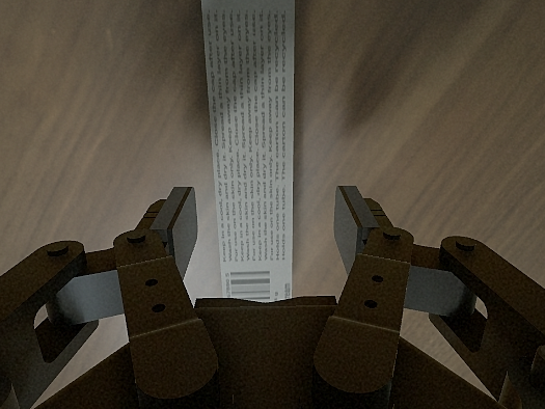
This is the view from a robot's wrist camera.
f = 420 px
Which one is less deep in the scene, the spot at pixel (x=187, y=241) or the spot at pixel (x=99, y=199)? spot at pixel (x=187, y=241)
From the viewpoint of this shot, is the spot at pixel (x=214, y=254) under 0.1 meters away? no
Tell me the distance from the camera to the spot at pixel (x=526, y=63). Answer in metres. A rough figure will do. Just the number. 0.18
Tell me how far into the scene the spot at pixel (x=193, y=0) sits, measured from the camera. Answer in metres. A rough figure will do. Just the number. 0.16
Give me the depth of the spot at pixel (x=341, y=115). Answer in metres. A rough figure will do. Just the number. 0.18
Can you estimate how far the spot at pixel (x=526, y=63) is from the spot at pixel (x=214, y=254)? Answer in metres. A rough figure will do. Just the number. 0.17
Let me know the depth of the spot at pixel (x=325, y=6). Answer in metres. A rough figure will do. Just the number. 0.16
